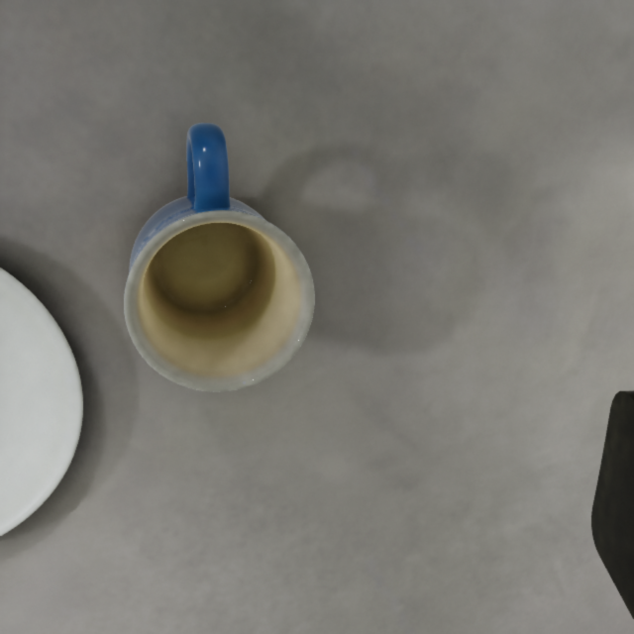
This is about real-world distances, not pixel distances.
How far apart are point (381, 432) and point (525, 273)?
10.3 centimetres

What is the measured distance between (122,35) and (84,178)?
0.181 feet

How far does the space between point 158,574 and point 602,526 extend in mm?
291

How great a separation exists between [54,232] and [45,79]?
57 mm

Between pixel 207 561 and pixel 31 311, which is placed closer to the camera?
pixel 31 311

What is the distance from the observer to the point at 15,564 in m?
0.314

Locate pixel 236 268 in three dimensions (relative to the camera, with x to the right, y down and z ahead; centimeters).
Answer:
(-3.3, -2.0, 28.6)

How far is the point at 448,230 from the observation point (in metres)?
0.315

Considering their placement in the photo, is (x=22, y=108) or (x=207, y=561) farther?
(x=207, y=561)

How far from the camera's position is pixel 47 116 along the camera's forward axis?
0.260m

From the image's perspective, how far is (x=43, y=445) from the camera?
28.7cm

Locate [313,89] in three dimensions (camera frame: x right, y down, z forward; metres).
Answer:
(-0.001, -0.092, 0.281)

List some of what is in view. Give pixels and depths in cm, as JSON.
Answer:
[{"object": "blue cup", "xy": [182, 296], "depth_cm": 28.5}]

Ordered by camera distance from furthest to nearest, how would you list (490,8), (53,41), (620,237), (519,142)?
(620,237) > (519,142) > (490,8) > (53,41)

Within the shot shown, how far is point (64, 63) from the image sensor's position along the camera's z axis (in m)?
0.256

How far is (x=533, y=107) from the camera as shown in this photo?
30.6 cm

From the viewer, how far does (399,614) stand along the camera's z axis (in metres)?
0.380

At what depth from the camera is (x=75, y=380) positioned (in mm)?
277
